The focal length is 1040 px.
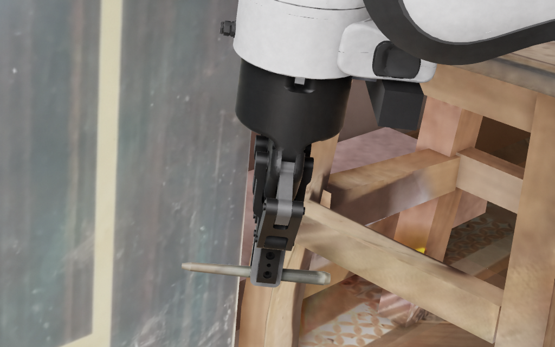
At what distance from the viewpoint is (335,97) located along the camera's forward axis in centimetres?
66.9

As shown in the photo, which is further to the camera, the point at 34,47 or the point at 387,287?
the point at 387,287

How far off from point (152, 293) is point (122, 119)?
0.195 meters

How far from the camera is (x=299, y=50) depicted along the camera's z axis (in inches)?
25.08

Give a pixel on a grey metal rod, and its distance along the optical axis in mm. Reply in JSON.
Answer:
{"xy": [237, 272], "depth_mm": 755}

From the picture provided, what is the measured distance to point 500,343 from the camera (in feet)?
3.143

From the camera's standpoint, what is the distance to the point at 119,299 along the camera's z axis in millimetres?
968

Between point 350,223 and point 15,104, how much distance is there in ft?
1.313

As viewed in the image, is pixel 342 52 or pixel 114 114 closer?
pixel 342 52

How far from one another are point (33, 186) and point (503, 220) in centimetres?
105.2

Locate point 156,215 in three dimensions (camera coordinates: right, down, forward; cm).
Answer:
(-11.2, 3.9, 96.4)

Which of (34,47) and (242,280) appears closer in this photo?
(34,47)

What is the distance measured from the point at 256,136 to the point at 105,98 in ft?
0.651

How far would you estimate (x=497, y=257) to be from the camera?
160.7 centimetres

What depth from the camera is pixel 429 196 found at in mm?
1243

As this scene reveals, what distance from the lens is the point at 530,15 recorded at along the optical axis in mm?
527

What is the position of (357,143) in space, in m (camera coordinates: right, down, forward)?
(0.124, -0.046, 1.612)

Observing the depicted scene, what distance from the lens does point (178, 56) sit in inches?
35.85
